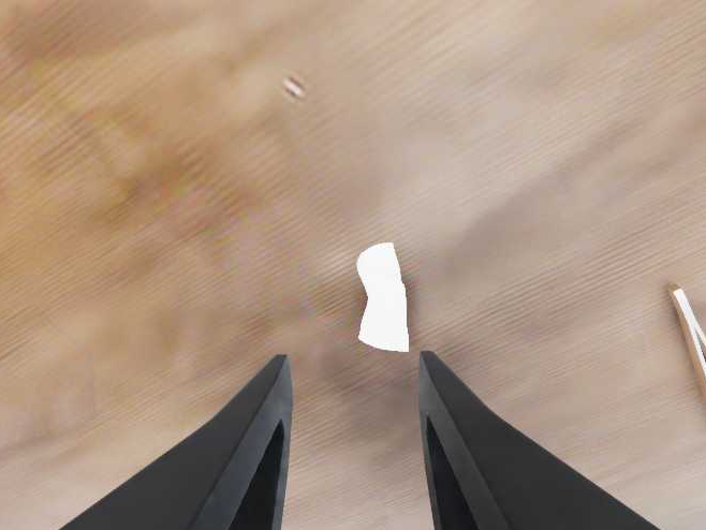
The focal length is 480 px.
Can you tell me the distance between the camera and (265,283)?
0.418 ft

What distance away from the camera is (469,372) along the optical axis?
14.2cm

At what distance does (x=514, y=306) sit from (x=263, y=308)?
0.068 metres

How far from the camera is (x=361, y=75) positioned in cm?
10.2

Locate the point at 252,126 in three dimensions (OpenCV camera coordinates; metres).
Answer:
(-0.022, -0.031, 0.108)

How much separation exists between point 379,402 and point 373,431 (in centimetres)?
1.3

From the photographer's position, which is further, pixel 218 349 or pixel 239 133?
pixel 218 349

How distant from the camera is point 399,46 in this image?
0.099 metres

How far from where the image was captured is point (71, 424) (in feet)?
0.501

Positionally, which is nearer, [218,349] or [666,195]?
[666,195]

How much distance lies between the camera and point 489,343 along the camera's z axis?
13.7 cm

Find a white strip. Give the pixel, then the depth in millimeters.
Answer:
(386, 308), 121 millimeters

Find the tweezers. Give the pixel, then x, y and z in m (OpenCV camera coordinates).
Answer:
(691, 323), at (0.090, 0.016, 0.125)

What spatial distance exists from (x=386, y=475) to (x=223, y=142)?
0.399 ft

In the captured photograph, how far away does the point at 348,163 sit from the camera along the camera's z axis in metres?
0.111

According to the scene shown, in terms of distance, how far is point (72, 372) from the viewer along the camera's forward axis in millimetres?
142

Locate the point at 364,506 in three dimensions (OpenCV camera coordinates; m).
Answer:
(0.004, 0.088, 0.173)

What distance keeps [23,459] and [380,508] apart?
4.79 inches
